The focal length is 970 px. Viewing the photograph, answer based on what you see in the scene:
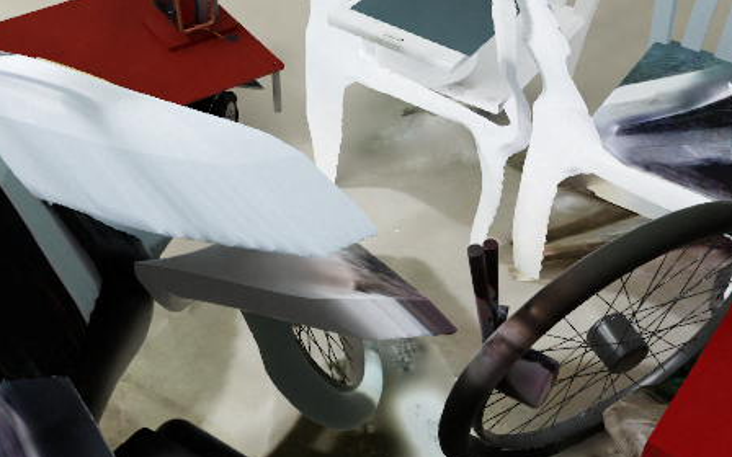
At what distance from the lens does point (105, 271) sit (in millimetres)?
1422

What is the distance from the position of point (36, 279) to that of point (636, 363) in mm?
1004

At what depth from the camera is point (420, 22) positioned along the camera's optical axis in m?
2.02

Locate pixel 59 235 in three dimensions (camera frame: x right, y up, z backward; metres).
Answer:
(-0.361, -0.009, -1.144)

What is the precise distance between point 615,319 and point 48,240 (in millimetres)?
943

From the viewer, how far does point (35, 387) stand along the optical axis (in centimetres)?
117.9

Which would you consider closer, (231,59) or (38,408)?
(38,408)

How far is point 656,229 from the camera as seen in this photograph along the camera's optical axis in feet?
4.50

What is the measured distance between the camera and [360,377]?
1851 mm

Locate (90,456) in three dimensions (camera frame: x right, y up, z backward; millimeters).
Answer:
(-337, -279, -1180)

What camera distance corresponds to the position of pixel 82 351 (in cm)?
141.0

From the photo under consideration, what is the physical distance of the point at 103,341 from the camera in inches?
57.27

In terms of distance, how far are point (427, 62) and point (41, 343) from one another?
1.10 m

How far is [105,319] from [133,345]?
0.411 feet

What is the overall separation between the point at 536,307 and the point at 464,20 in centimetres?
84.9

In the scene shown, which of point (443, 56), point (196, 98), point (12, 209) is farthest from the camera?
point (196, 98)

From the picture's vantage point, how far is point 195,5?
2.38 metres

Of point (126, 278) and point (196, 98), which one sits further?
point (196, 98)

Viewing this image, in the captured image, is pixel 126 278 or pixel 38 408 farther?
pixel 126 278

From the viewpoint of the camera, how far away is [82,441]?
1.18 m

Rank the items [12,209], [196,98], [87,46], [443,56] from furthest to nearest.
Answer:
[87,46], [196,98], [443,56], [12,209]

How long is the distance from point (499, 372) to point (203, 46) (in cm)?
130.3

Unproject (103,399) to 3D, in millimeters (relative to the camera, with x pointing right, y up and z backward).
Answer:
(-406, -264, -1497)
